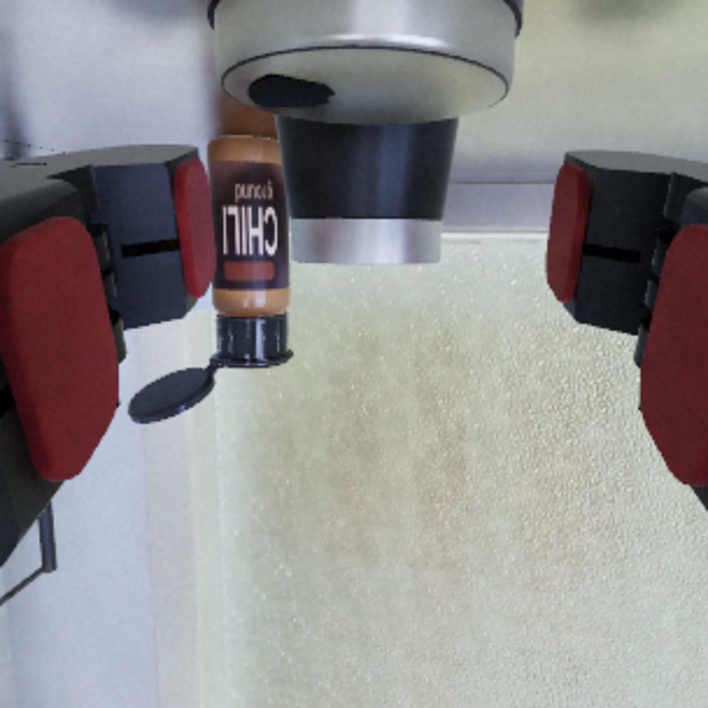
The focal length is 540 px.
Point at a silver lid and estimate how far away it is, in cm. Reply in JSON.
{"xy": [306, 33], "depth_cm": 7.9}
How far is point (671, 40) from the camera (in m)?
0.124
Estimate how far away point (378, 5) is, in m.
0.077
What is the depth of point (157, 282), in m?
0.129
